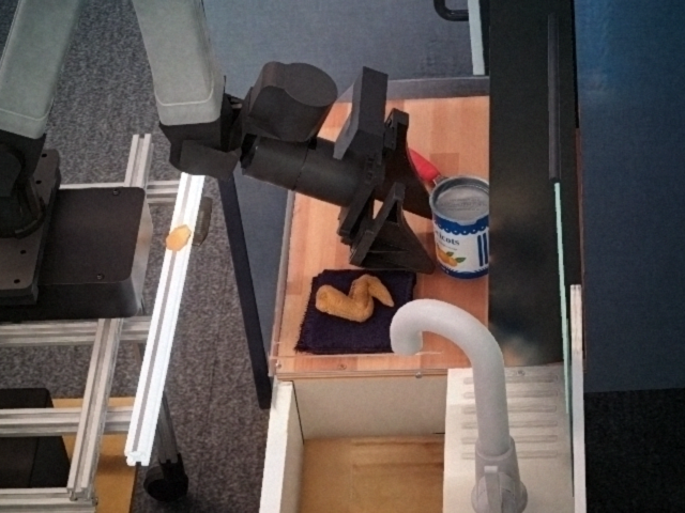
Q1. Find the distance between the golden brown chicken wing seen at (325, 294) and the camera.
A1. ~213 centimeters

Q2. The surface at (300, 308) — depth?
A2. ~217 centimeters

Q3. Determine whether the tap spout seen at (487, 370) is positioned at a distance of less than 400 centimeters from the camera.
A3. yep

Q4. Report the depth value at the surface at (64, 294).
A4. ~217 centimeters

